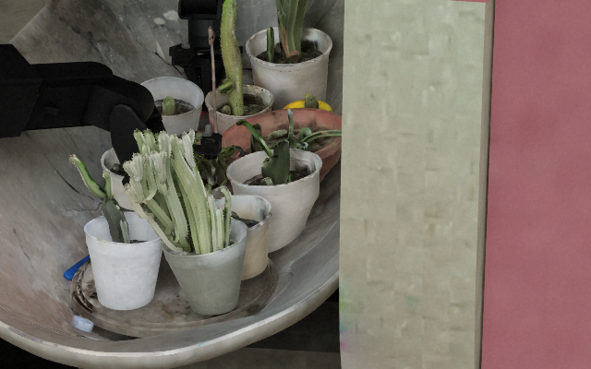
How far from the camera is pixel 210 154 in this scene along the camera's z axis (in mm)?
2863

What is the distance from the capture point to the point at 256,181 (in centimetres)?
298.9

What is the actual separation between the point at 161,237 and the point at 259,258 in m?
0.160

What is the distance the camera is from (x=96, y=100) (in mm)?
2846

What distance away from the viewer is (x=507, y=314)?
2.304m

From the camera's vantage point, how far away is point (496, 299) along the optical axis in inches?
90.52

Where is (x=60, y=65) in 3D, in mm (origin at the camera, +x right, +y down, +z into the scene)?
(-313, -159, 2828)

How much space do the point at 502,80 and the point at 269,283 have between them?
733 mm

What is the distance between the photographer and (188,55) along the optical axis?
3.239 m

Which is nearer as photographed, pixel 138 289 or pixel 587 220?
pixel 587 220

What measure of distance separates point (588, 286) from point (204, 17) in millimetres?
1188

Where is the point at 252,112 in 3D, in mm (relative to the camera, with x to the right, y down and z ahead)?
(-65, -110, 3223)

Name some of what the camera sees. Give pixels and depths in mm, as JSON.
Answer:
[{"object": "thin stick", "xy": [211, 45], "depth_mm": 3078}, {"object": "white container", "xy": [128, 277], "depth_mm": 2765}, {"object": "potted cactus", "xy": [171, 184], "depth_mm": 2714}, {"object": "white pot", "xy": [283, 225], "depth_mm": 2919}]

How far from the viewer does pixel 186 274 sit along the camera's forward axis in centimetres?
272.8

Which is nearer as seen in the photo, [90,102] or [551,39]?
[551,39]

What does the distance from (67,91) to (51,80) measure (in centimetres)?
3.2

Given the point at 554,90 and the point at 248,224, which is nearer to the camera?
the point at 554,90

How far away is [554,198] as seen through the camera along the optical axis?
223.7 cm
